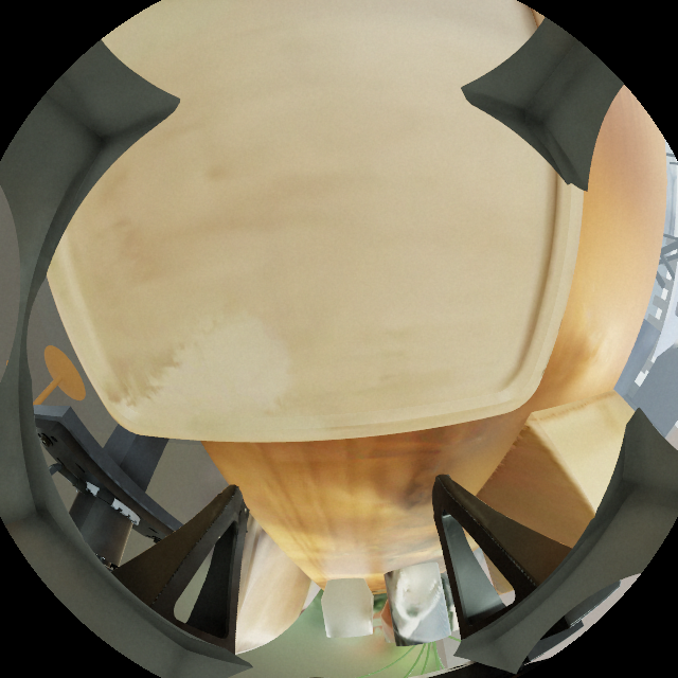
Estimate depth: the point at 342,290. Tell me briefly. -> It's roughly 7.4 centimetres from the lens.
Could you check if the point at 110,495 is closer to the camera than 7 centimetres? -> No
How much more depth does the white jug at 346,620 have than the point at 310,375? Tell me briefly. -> by 16.7 centimetres
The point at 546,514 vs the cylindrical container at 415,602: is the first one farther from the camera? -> No
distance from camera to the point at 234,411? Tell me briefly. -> Estimated at 9.4 centimetres.
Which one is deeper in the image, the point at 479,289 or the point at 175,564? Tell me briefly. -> The point at 479,289 is farther.
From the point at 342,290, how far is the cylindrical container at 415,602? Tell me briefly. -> I'd say 47.8 centimetres.
